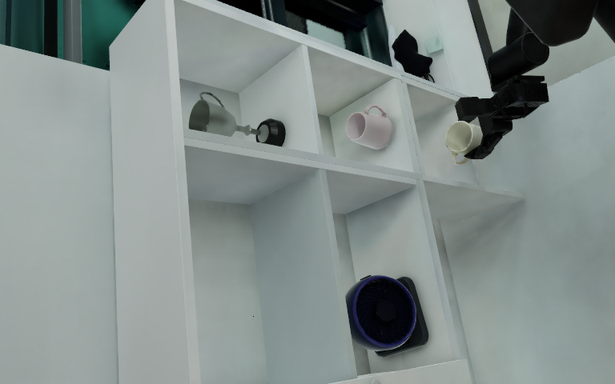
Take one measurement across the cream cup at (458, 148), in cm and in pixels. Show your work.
Physical span ≈ 11.3 cm
Endpoints: (454, 163), (468, 122)
Span in pixels = sqrt((468 - 454)^2 + (163 - 122)^2) = 43 px
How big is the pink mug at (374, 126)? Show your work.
Physical span ≈ 11.4 cm
Endpoints: (348, 118), (392, 132)
Span in pixels = sqrt((392 - 348)^2 + (132 - 118)^2) = 46 px
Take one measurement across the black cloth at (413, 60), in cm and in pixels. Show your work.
Physical span ≈ 10.4 cm
Endpoints: (403, 69), (421, 54)
Span in pixels = sqrt((421 - 403)^2 + (69 - 54)^2) = 23 px
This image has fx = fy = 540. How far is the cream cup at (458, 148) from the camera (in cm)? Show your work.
Distance from the camera = focal length * physical span / span in pixels = 540 * 11.3 / 43 = 141.9 cm
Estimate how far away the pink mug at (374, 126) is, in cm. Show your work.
Distance from the camera = focal length * physical span / span in pixels = 540 * 11.4 / 46 = 133.8 cm
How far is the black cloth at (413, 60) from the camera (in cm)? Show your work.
Distance from the camera = focal length * physical span / span in pixels = 540 * 10.4 / 23 = 244.2 cm
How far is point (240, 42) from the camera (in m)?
1.14
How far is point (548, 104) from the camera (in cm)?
162.0
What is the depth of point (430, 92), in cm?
147.5
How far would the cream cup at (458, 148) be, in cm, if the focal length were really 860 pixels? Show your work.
Distance from the camera = focal length * physical span / span in pixels = 860 * 11.3 / 43 = 226.0 cm
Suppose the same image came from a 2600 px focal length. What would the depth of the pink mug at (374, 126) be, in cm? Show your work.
Distance from the camera = focal length * physical span / span in pixels = 2600 * 11.4 / 46 = 644.3 cm
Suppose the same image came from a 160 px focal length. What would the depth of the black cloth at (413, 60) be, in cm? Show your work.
Distance from the camera = focal length * physical span / span in pixels = 160 * 10.4 / 23 = 72.3 cm
